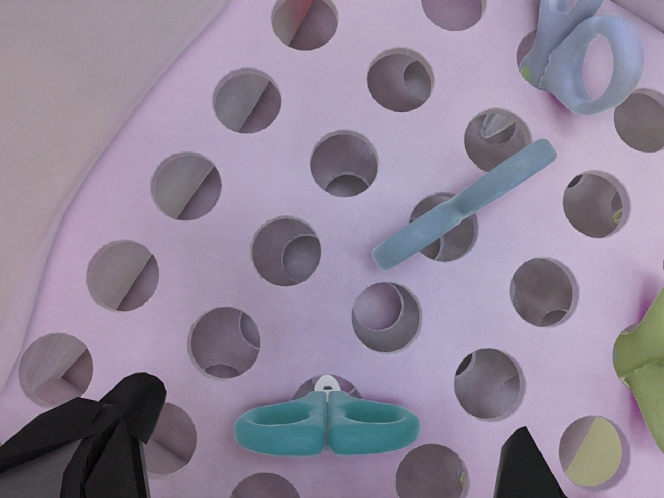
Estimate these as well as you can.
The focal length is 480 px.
- How far does the camera sit from the spot at 556,142?
A) 1.6 inches
B) 4.4 inches
C) 2.7 inches
D) 7.2 inches
- D) 7.2 inches
- What is the direct line distance between the spot at 119,194 and the teal scissors at 377,422?
A) 7.7 inches
B) 4.8 inches
C) 3.0 inches
D) 1.9 inches
- B) 4.8 inches
- Depth reading at the spot at 654,23?
A) 7.4 inches
B) 10.9 inches
- A) 7.4 inches
